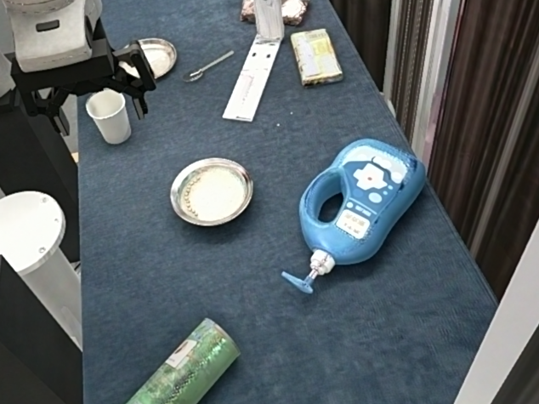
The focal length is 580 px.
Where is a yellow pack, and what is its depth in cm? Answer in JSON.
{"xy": [313, 45], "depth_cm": 120.9}
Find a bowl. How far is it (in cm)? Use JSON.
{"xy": [194, 172], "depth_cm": 99.5}
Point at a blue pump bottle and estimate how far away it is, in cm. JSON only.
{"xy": [367, 167], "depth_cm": 92.4}
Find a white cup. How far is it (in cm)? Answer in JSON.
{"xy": [111, 122], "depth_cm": 105.4}
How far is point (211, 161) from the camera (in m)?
1.001
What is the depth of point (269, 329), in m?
0.828
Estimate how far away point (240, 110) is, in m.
1.124
